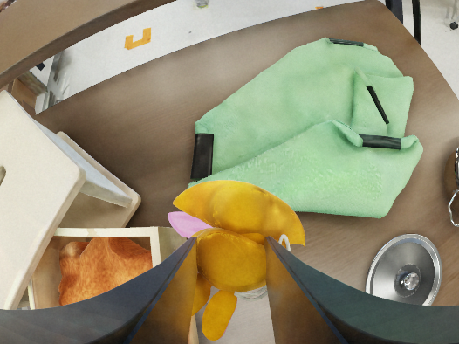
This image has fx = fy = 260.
- the green cloth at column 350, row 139 distance from fingertips: 17.2 cm
- forward reach from the gripper tips to the wooden chest at column 0, row 173: 4.8 cm
- lateral correction for the wooden chest at column 0, row 173: left 19.0 cm
